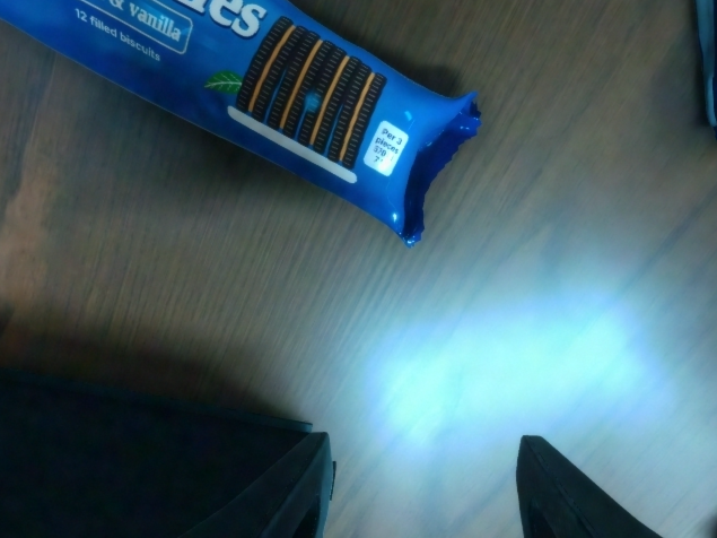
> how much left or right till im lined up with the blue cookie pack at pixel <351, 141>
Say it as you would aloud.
Twenty-three millimetres to the left.
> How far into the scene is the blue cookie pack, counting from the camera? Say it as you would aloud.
One hundred twenty millimetres.
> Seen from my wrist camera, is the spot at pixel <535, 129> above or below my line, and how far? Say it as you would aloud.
Sixty-eight millimetres up.
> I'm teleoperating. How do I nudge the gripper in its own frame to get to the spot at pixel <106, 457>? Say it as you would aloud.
One hundred twenty-four millimetres to the left, then forty-nine millimetres down, then forty millimetres forward.
